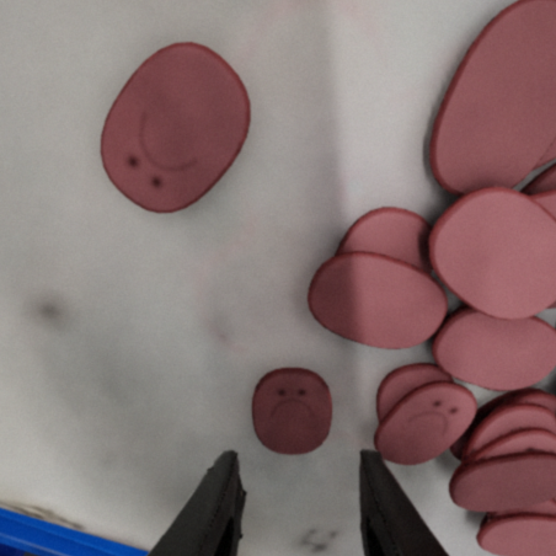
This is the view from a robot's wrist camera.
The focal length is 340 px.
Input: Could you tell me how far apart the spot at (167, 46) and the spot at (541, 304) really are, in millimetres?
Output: 95 mm
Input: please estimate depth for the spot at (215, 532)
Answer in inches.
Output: 2.7 in
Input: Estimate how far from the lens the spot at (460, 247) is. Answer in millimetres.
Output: 70 mm
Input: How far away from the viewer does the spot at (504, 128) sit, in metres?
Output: 0.065 m
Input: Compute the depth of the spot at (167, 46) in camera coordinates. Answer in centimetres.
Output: 6.6 cm
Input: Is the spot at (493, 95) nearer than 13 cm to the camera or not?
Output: yes
